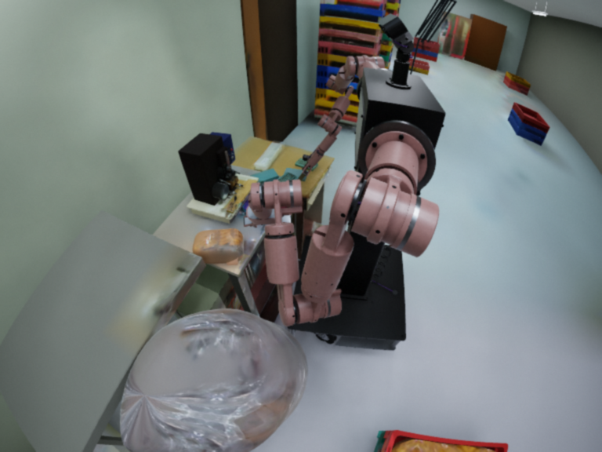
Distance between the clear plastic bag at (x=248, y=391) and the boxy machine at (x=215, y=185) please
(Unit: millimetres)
719 mm
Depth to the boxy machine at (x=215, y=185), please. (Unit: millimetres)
981 mm
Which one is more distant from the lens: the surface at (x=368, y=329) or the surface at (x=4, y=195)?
The surface at (x=368, y=329)
